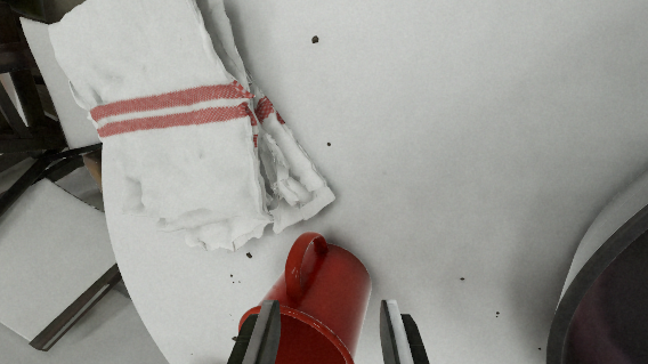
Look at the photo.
Operator: Farther one, the spot at pixel [267, 321] or the spot at pixel [10, 78]?
Robot: the spot at pixel [10, 78]
Operator: How much distance separates the camera from the spot at pixel [509, 291] in millimeters?
Robot: 207 millimetres
Operator: Tell me the distance from the viewpoint to the white cloth at [184, 98]. In millimeters, please.
Robot: 197 millimetres
Operator: Relative to the spot at pixel [561, 265], how far back does the spot at pixel [81, 134] sit in millimeters?
Robot: 696 millimetres
Operator: is the spot at pixel [112, 171] behind the spot at pixel [429, 223] depth-wise
Robot: yep
